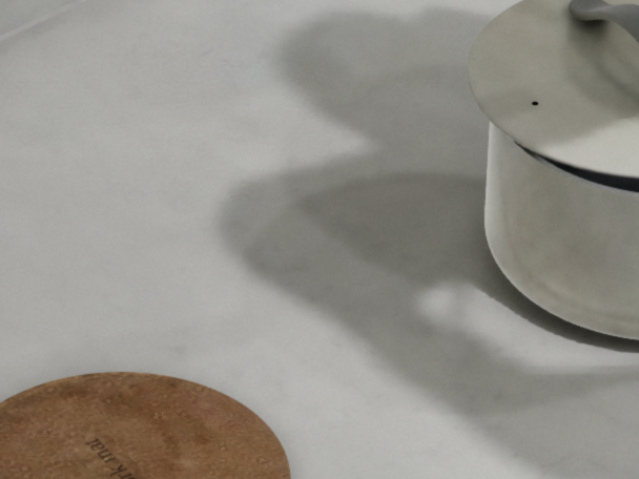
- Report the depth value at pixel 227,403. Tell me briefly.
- 2.34 meters, roughly.
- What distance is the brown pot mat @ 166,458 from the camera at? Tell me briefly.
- About 2.30 meters.
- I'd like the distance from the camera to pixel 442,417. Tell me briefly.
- Roughly 2.35 meters from the viewpoint.
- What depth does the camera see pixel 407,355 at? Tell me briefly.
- Around 2.39 meters.
